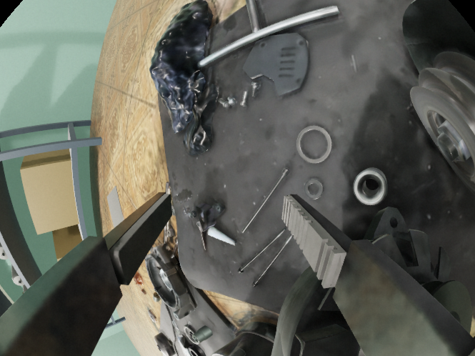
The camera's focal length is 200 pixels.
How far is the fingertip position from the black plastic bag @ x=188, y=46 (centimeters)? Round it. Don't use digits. Twenty-six centimetres
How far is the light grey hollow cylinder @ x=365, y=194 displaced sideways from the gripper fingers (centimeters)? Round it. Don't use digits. Right ten centimetres
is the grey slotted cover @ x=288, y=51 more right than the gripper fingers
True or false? True
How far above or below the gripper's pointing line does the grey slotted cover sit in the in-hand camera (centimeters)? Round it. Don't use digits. Up thirteen centimetres
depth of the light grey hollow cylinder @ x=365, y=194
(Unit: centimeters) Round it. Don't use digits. Thirteen centimetres
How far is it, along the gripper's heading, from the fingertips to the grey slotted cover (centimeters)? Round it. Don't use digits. Eleven centimetres
